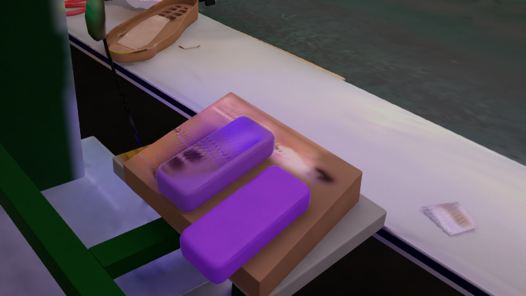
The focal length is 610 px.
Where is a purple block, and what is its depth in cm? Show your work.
Pixel: (253, 213)
Endpoints: (225, 198), (266, 245)
Size in pixels = √((266 - 225)² + (245 - 198)²) = 62 px
Physical size ≈ 5.2 cm
Depth = focal length × physical size / size in pixels = 610 × 5.2 / 62 = 51.2 cm
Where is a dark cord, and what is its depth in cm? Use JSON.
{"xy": [138, 140], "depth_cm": 81.7}
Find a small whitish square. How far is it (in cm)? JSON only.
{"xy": [456, 216], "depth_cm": 68.6}
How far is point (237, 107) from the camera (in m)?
0.673
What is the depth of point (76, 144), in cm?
85.0
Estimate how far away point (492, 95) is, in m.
1.061
